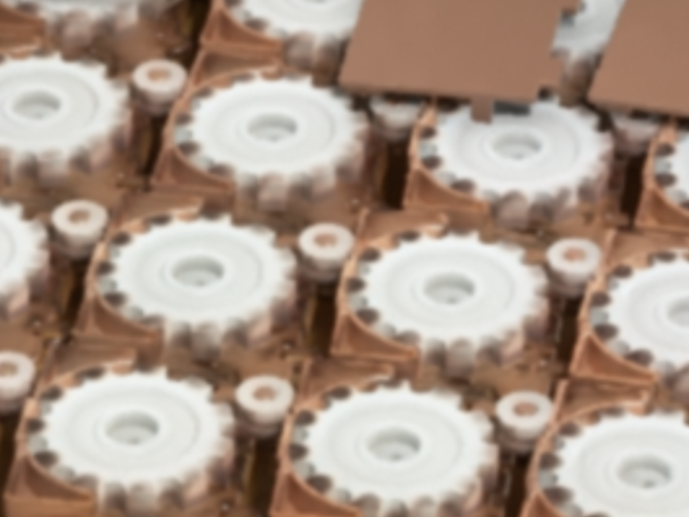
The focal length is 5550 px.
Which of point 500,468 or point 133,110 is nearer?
point 500,468

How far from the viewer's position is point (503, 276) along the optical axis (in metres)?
1.282

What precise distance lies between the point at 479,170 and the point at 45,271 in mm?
108

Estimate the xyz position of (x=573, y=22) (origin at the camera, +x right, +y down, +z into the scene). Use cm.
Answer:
(5.6, -5.8, 136.4)

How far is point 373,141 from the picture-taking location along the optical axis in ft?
4.389

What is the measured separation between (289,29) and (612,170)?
0.302 ft

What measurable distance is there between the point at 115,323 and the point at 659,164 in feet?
0.463

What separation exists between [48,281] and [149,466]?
3.16 inches

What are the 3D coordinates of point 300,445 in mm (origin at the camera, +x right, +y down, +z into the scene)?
(-10, 41, 1230)

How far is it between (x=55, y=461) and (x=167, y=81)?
14.8 cm

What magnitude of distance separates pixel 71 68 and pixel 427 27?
3.43 inches

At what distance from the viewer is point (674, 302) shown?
1.273m

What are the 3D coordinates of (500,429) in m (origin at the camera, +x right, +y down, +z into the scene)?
(0.035, 0.038, 1.244)

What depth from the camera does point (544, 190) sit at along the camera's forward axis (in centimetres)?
130.7

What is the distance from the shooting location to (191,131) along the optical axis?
52.23 inches

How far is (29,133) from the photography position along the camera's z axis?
1.327 meters

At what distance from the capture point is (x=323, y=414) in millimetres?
1239

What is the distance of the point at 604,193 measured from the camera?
131.8cm

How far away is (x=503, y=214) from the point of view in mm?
1306
